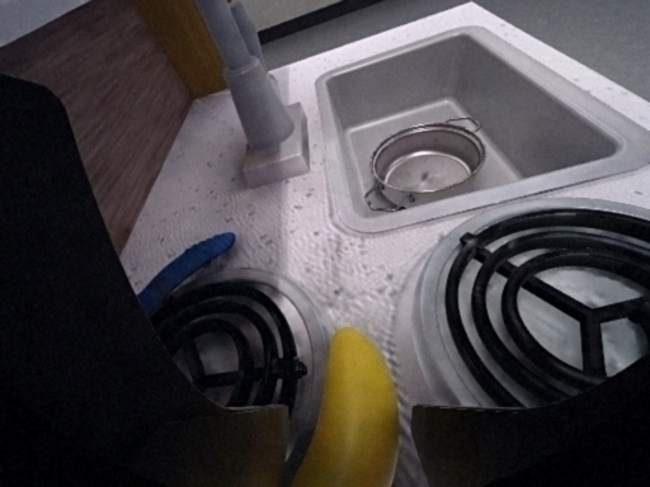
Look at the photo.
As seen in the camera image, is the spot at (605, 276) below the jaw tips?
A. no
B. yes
A. no
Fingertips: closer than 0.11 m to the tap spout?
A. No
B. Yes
A. No
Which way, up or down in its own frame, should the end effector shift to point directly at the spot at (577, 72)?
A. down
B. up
B. up
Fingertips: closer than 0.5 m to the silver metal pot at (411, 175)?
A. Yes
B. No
A. Yes
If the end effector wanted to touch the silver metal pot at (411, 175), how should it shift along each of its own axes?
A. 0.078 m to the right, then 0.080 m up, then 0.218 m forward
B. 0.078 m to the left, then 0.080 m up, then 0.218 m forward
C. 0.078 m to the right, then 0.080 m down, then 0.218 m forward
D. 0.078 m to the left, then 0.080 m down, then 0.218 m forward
A. 0.078 m to the right, then 0.080 m up, then 0.218 m forward
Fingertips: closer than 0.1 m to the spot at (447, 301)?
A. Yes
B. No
A. Yes
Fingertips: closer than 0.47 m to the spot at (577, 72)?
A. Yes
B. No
A. Yes
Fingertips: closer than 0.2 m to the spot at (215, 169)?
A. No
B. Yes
A. No
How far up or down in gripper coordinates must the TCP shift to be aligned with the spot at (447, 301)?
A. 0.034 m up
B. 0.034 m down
A. 0.034 m up
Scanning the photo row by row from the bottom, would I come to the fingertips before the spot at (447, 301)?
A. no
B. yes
B. yes
